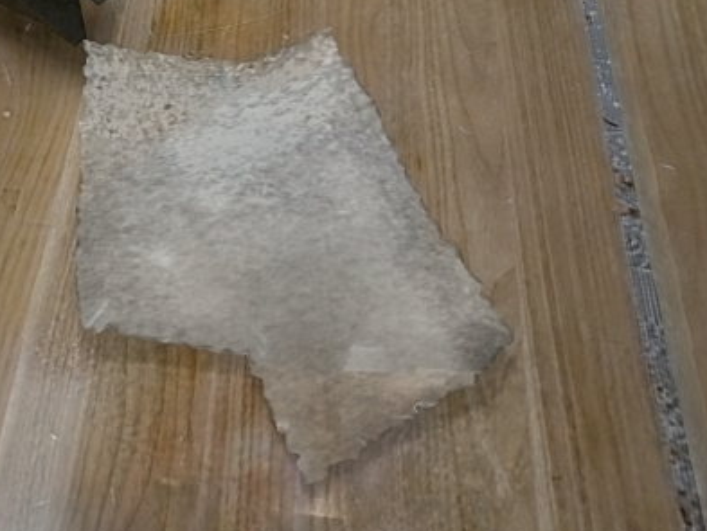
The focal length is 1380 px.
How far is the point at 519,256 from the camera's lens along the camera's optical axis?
85.7cm

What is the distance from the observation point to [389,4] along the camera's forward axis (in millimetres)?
1009

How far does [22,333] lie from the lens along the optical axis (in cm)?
75.5

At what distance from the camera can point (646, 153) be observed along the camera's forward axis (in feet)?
3.084

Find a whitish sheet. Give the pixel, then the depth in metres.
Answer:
(324, 312), 0.778 metres

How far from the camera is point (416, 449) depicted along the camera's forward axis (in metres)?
0.749

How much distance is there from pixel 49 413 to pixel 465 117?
364 millimetres

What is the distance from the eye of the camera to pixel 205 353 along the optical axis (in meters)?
0.768

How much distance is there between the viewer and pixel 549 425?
77.5cm

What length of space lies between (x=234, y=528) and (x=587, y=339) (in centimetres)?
24.6

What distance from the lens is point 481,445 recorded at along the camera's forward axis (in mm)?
758

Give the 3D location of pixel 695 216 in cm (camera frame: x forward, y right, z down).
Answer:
(90.6, 21.4, -3.2)

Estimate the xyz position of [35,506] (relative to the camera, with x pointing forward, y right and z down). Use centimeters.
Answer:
(68.5, -16.0, 12.1)
